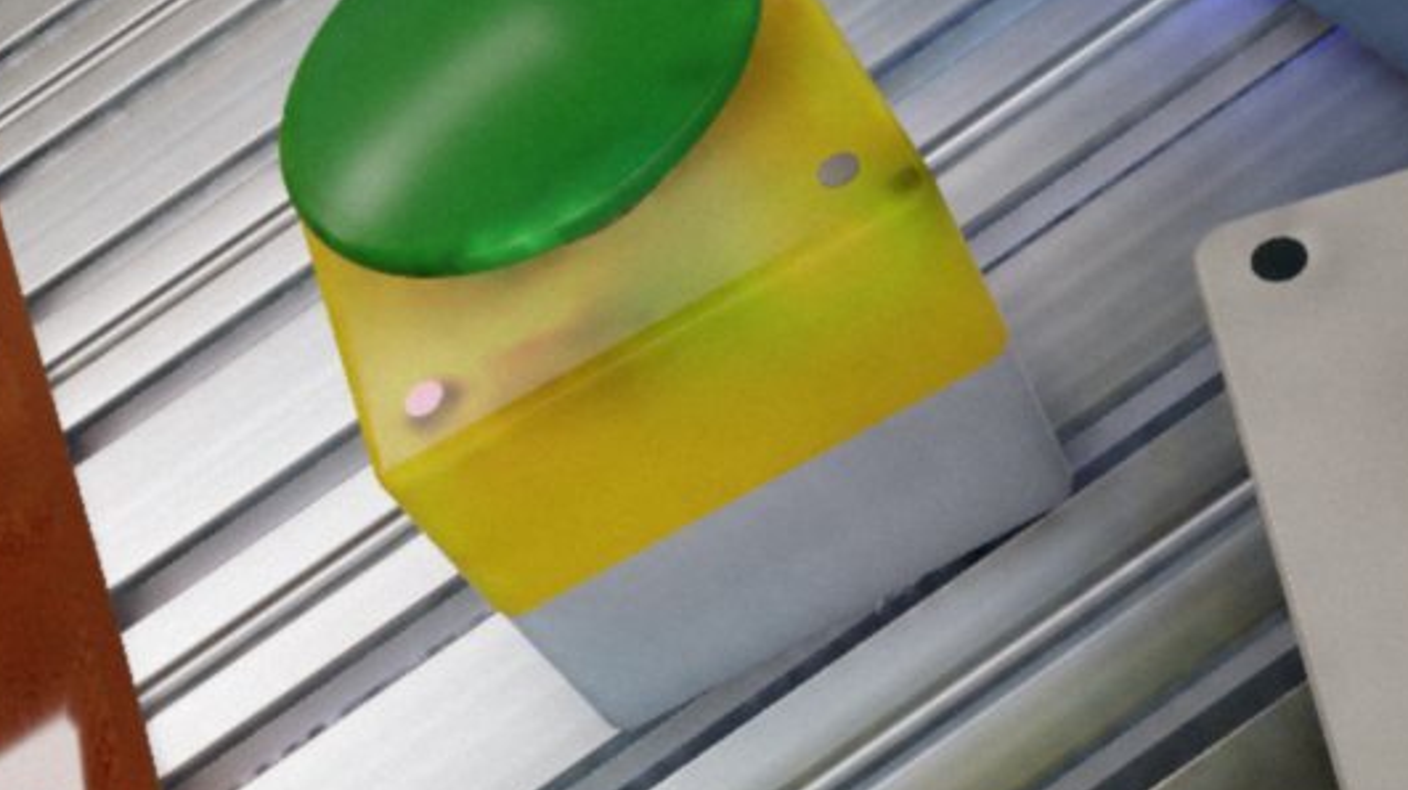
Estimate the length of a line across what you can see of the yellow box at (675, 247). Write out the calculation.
True span ≈ 7.0 cm
Edges: (358, 415), (902, 127)
Apparent span = sqrt((902 - 358)^2 + (415 - 127)^2) = 616 px
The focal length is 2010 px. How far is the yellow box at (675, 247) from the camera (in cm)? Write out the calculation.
Depth = focal length * true span / apparent span = 2010 * 7.0 / 616 = 22.8 cm
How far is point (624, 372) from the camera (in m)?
0.223
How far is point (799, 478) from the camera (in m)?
0.245
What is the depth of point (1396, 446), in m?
0.161
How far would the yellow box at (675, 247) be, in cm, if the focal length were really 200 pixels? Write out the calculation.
Depth = focal length * true span / apparent span = 200 * 7.0 / 616 = 2.3 cm
